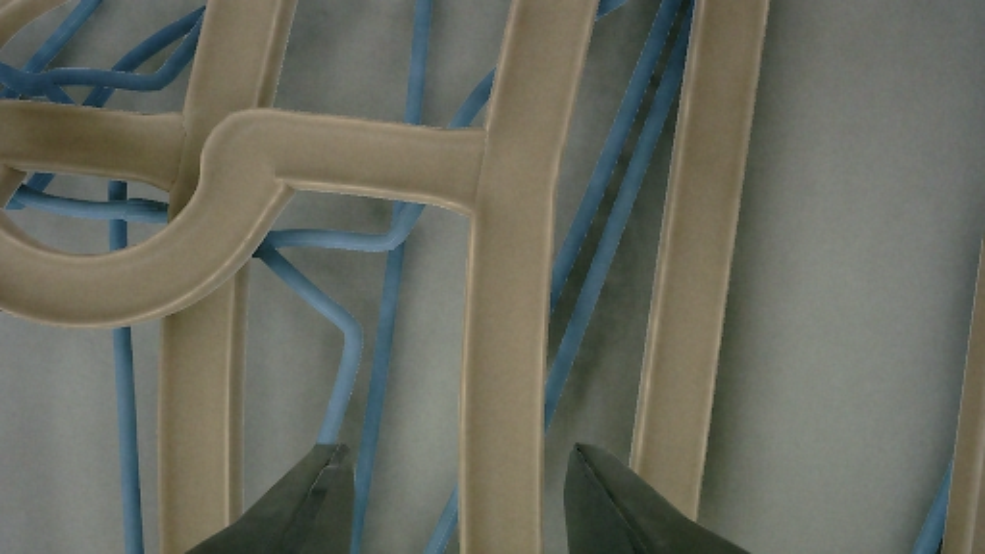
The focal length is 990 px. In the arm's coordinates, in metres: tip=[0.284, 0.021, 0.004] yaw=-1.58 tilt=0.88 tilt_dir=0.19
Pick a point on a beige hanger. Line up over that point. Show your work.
Beige hanger: pixel (503, 426)
Where the gripper would land: (516, 410)
Error right in the image ≈ -0.002 m
Error up in the image ≈ -0.003 m
Image right, in the arm's axes = (cos(yaw), sin(yaw)) = (cos(-1.58), sin(-1.58)) = (-0.009, -1.000)
Image up, in the arm's axes = (-sin(yaw), cos(yaw)) = (1.000, -0.009)
Move = error right × image right + error up × image up = -0.002 × (-0.009, -1.000) + (-0.003) × (1.000, -0.009) = (-0.003, 0.002) m
Goal = tip + move = (0.284, 0.021) + (-0.003, 0.002) = (0.281, 0.023) m
Distance to move = √((-0.003)² + 0.002²) = 0.004 m
Lined up to begin with (within 0.02 m)? 0.004 < 0.02, so yes
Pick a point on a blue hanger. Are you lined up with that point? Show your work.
Blue hanger: pixel (381, 356)
Where the gripper would land: (516, 410)
Error right in the image ≈ -0.036 m
Error up in the image ≈ 0.010 m
Image right, in the arm's axes = (cos(yaw), sin(yaw)) = (cos(-1.58), sin(-1.58)) = (-0.009, -1.000)
Image up, in the arm's axes = (-sin(yaw), cos(yaw)) = (1.000, -0.009)
Move = error right × image right + error up × image up = -0.036 × (-0.009, -1.000) + 0.010 × (1.000, -0.009) = (0.010, 0.036) m
Goal = tip + move = (0.284, 0.021) + (0.010, 0.036) = (0.294, 0.057) m
Distance to move = √(0.010² + 0.036²) = 0.037 m
Lined up (within 0.02 m)? 0.037 ≥ 0.02, so no
